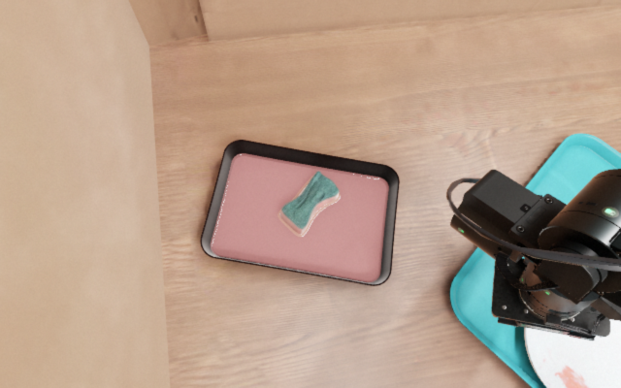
The spot at [78, 297] vs the rectangular container at pixel [249, 182], which is nearer the lens?
Answer:
spot at [78, 297]
The spot at [64, 25] vs the sponge at pixel [293, 214], which is nearer the lens?
Answer:
spot at [64, 25]
The spot at [444, 232] vs the spot at [510, 2], which is nearer the lens?
Answer:
spot at [444, 232]
The spot at [613, 293] vs the spot at [190, 121], which is nearer the lens?
Answer:
spot at [613, 293]
Please tell me the depth of the spot at [487, 86] as seen from the camera. (Unit: centimeters) No need to be exact.
Answer:
72
